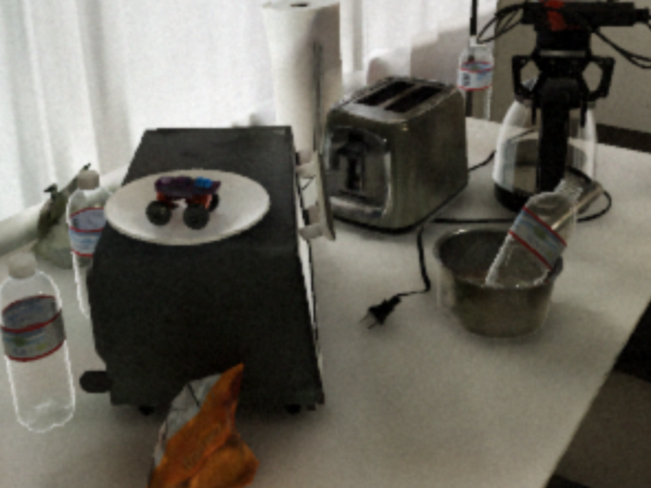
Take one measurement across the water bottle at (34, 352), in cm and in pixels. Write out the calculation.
True span ~ 6.1 cm
Edge pixels: (4, 357), (66, 347)
Span in pixels = sqrt((66 - 4)**2 + (357 - 347)**2) = 63 px
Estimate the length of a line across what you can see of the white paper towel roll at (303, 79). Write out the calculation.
True span ~ 12.4 cm
Edge pixels: (273, 81), (341, 77)
Span in pixels = sqrt((341 - 273)**2 + (81 - 77)**2) = 68 px
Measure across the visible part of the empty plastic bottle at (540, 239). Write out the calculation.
True span ~ 7.2 cm
Edge pixels: (512, 225), (563, 251)
Span in pixels = sqrt((563 - 512)**2 + (251 - 225)**2) = 57 px
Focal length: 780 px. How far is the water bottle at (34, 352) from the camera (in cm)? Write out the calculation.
Depth = focal length * true span / span in pixels = 780 * 6.1 / 63 = 75.5 cm
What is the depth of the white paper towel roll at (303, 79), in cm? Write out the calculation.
Depth = focal length * true span / span in pixels = 780 * 12.4 / 68 = 142.2 cm
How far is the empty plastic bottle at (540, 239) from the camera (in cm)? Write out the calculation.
Depth = focal length * true span / span in pixels = 780 * 7.2 / 57 = 98.5 cm
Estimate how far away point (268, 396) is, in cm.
81.2
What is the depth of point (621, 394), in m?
1.909
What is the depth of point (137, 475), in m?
0.766
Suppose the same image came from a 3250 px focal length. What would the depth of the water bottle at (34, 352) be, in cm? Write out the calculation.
Depth = focal length * true span / span in pixels = 3250 * 6.1 / 63 = 314.7 cm
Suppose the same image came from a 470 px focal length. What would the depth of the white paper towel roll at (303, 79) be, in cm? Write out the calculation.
Depth = focal length * true span / span in pixels = 470 * 12.4 / 68 = 85.7 cm
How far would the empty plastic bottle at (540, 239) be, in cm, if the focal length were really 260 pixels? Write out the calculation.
Depth = focal length * true span / span in pixels = 260 * 7.2 / 57 = 32.8 cm
